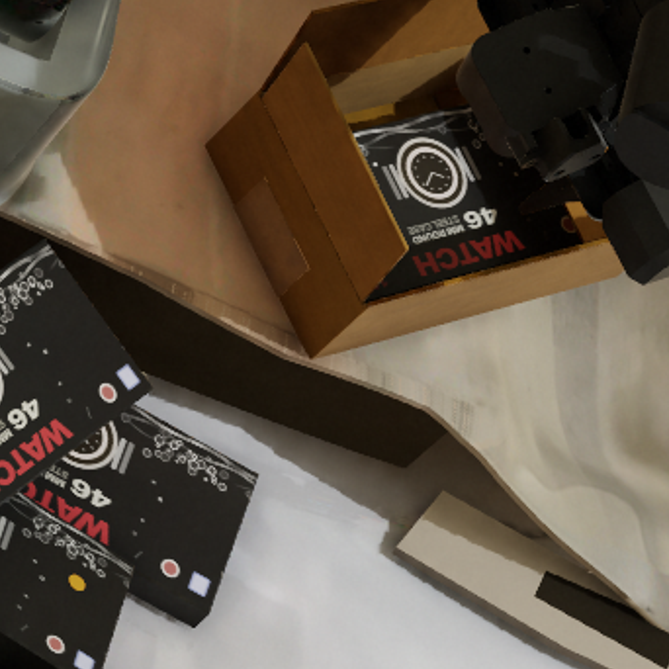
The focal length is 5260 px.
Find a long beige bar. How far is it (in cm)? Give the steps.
Location: (611, 644)
Edges: (539, 641), (581, 567)
Size in the image = sqrt((581 - 539)^2 + (641 - 567)^2) = 85 px
Physical size ≈ 4.2 cm
Distance = focal length * physical size / size in the image = 5260 * 4.2 / 85 = 259.9 cm
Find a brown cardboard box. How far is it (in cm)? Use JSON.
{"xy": [327, 196], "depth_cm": 235.5}
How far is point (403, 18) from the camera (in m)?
2.394
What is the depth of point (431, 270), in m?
2.431
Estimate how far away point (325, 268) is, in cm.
237.2
